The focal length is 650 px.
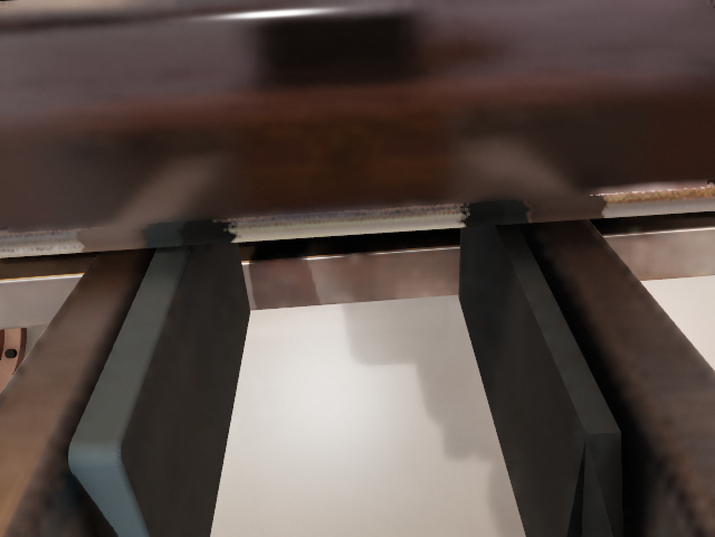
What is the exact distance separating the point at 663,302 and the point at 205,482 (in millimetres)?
734

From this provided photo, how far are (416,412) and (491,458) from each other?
3.65 inches

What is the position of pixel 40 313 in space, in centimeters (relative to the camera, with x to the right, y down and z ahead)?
(-5.6, 0.8, 11.4)

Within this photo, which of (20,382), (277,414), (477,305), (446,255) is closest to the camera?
(20,382)

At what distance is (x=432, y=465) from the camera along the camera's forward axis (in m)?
0.691

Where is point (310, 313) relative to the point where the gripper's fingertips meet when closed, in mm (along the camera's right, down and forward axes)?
(-51, 54, 629)

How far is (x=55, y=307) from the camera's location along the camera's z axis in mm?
113

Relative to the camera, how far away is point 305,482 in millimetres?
691

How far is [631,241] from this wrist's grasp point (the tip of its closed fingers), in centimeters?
5.9

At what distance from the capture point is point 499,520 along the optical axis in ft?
2.249

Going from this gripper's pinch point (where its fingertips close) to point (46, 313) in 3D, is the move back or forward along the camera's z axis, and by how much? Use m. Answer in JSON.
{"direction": "forward", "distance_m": 0.035}

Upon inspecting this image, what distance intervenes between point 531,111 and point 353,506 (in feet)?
2.282

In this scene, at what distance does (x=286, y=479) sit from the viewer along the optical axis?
0.692m

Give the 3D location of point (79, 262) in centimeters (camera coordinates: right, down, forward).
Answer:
(-4.9, -0.1, 11.5)

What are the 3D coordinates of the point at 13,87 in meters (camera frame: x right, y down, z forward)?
(-0.023, -0.012, 0.043)

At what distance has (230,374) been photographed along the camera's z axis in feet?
0.228

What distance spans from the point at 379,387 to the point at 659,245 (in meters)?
0.602

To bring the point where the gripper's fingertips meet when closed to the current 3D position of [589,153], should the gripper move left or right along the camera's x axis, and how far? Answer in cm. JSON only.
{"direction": "right", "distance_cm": 1.8}

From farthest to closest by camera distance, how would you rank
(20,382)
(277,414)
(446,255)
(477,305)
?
(277,414), (446,255), (477,305), (20,382)

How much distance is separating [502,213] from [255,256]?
0.070 meters

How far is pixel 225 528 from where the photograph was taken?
0.688 m

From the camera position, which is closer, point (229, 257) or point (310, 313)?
point (229, 257)

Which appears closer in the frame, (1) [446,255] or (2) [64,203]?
(2) [64,203]

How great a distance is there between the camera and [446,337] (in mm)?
703

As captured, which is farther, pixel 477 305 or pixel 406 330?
pixel 406 330

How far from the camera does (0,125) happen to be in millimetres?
44

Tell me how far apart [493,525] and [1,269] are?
66.4 centimetres
